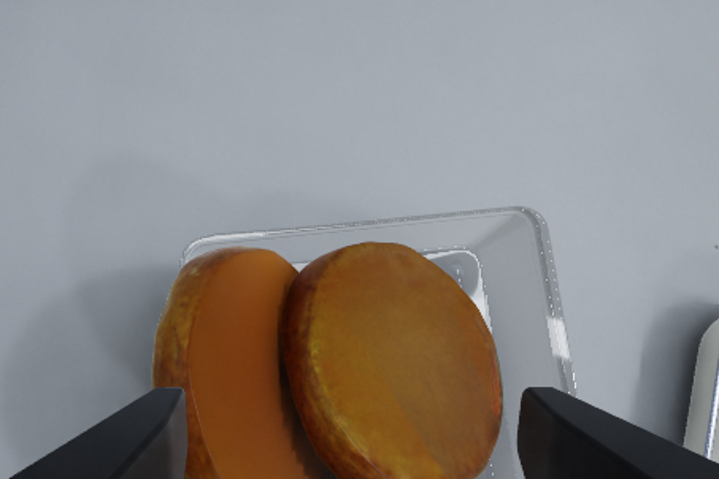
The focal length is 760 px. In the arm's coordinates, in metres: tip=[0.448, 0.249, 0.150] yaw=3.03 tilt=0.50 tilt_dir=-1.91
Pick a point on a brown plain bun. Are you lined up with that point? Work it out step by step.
Brown plain bun: at (396, 386)
Going straight down, the gripper lands at: (263, 409)
Error right in the image ≈ 0.047 m
Error up in the image ≈ 0.007 m
Image right, in the arm's axes = (cos(yaw), sin(yaw)) = (cos(3.03), sin(3.03)) = (-0.994, 0.111)
Image up, in the arm's axes = (-sin(yaw), cos(yaw)) = (-0.111, -0.994)
Move = error right × image right + error up × image up = 0.047 × (-0.994, 0.111) + 0.007 × (-0.111, -0.994) = (-0.047, -0.002) m
Goal = tip + move = (0.448, 0.249) + (-0.047, -0.002) = (0.401, 0.247) m
Distance to move = √((-0.047)² + (-0.002)²) = 0.047 m
Lined up (within 0.02 m)? 0.047 ≥ 0.02, so no
